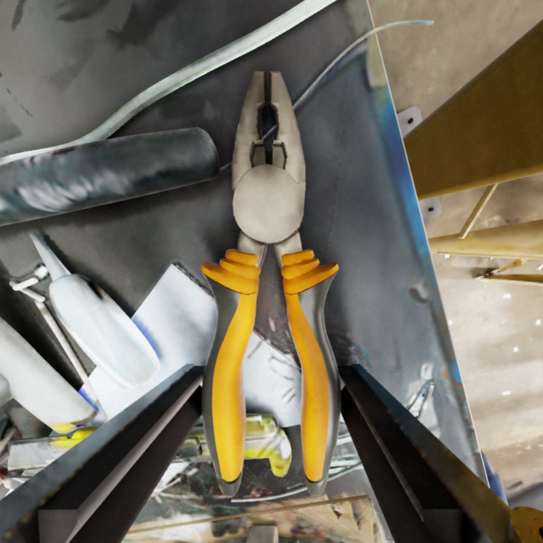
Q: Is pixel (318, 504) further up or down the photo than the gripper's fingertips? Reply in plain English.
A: Pixel (318, 504) is further down in the photo.
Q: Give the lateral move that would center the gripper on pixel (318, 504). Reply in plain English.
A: The sideways correction needed to align the end effector with pixel (318, 504) is 3.1 cm to the right.
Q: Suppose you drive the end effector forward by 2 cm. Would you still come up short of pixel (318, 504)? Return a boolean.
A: True
